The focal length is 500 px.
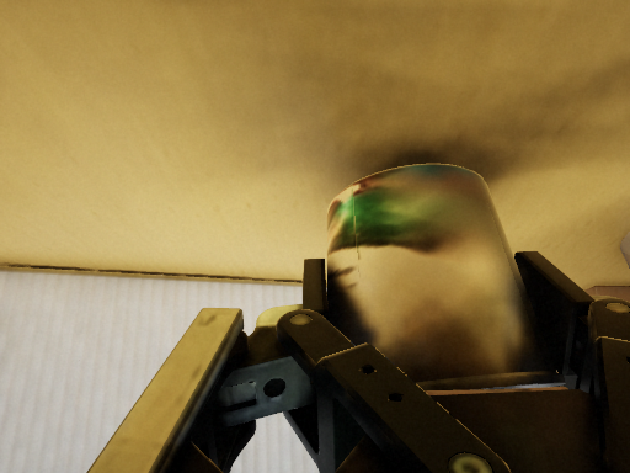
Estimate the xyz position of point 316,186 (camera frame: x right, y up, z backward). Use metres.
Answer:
(0.001, 0.019, -0.191)

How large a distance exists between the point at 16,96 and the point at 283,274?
176 mm

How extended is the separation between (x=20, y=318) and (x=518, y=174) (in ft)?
0.811

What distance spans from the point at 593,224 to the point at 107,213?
0.710 ft

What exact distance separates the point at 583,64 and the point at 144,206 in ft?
0.534

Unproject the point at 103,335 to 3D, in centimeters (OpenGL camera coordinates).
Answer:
(-11.1, -5.2, -26.3)

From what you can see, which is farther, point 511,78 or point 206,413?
point 511,78

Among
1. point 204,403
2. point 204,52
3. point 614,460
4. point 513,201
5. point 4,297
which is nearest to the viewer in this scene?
point 614,460

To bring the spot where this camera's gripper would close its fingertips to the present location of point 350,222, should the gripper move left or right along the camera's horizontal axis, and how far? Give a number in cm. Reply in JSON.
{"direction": "left", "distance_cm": 2.4}

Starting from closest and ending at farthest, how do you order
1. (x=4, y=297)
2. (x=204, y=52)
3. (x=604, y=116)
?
(x=204, y=52)
(x=604, y=116)
(x=4, y=297)

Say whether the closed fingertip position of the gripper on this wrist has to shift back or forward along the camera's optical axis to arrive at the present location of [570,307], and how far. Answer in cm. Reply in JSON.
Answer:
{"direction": "back", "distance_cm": 4.3}

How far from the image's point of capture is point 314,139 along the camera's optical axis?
6.36 inches

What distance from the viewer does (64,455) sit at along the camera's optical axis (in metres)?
0.237

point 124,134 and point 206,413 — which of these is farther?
point 124,134

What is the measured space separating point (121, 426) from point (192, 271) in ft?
0.684

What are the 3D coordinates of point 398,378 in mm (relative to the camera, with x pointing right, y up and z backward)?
(15, -25, -89)

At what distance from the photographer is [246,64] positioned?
0.423ft

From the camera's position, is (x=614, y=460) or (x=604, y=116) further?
(x=604, y=116)

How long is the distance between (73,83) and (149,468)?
0.348ft

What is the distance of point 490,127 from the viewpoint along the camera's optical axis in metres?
0.156

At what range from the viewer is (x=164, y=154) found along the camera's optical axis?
16.9 cm

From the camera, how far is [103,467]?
7.3 centimetres

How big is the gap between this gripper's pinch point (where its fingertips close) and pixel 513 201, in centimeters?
6.5

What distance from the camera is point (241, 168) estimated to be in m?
0.178

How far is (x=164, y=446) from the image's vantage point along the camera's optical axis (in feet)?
0.251

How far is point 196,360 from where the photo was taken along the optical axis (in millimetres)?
98

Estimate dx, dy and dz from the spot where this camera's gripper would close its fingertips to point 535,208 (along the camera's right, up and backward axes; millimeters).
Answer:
(59, 25, -42)
